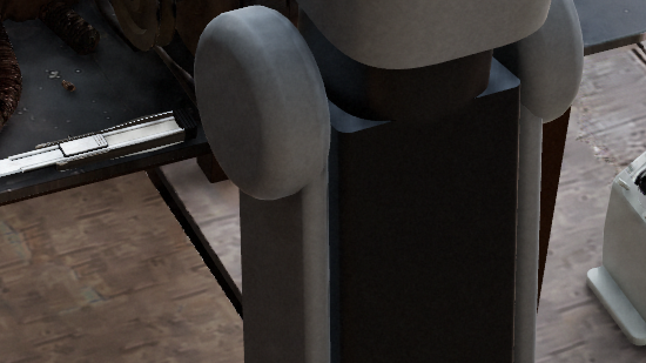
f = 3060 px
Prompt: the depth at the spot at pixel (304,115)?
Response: 7.2 ft

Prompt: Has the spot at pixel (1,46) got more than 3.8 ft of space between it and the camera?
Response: yes

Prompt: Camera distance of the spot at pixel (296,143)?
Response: 7.2 ft

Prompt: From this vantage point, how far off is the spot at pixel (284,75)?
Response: 7.2 ft

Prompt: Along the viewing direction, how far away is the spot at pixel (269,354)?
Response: 7.9 ft

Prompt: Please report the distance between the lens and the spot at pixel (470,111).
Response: 7.5 ft

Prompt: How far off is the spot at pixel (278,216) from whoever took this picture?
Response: 7.6 ft

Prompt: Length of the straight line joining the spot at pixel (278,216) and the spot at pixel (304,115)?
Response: 0.4 ft

